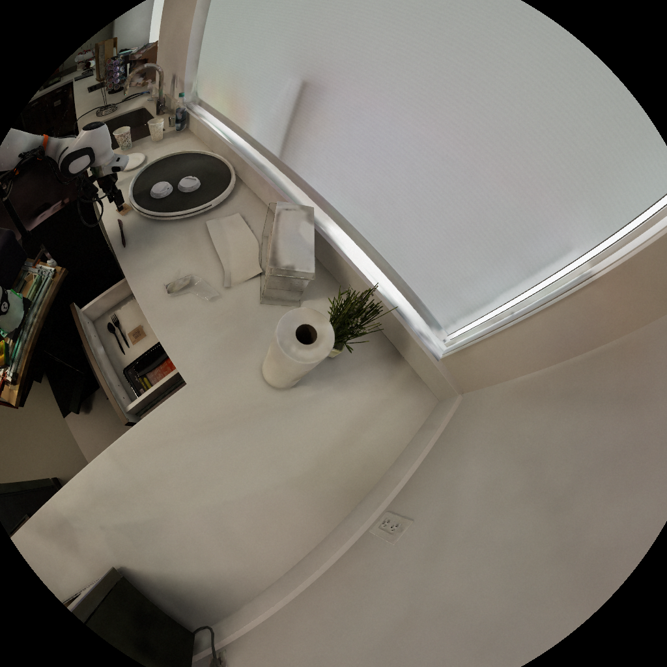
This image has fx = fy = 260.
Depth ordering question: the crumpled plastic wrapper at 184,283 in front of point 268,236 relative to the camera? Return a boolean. true
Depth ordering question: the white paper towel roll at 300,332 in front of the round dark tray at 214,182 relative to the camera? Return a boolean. true
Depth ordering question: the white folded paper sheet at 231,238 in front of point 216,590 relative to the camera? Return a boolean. false
